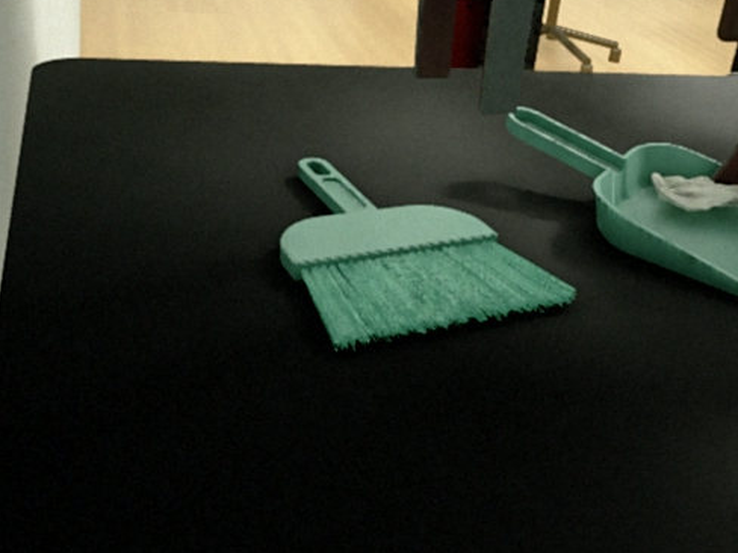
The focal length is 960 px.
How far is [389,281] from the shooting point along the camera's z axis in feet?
1.59

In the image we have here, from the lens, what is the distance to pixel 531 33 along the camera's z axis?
1.21 meters

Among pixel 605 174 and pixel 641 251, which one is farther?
pixel 605 174

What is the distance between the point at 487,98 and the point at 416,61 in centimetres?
7.2

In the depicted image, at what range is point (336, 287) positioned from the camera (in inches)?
18.90

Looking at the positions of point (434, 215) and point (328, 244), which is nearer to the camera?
point (328, 244)

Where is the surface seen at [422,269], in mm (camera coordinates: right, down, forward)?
(28, -4, 499)

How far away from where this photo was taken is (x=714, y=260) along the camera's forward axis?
0.55m

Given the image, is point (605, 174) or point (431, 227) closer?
point (431, 227)

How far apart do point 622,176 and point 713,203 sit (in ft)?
0.20

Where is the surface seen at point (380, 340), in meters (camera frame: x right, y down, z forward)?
(0.005, 0.030, 0.451)

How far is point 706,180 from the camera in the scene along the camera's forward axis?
0.61 metres

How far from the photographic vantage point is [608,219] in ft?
1.82

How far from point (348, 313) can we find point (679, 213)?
265 mm

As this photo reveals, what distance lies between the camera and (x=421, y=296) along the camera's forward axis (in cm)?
47.9

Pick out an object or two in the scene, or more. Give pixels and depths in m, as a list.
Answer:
- green hand brush (380, 284): 0.482 m
- white crumpled tissue (706, 192): 0.591 m

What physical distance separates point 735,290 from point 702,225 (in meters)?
0.09

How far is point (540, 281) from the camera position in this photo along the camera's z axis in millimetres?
496
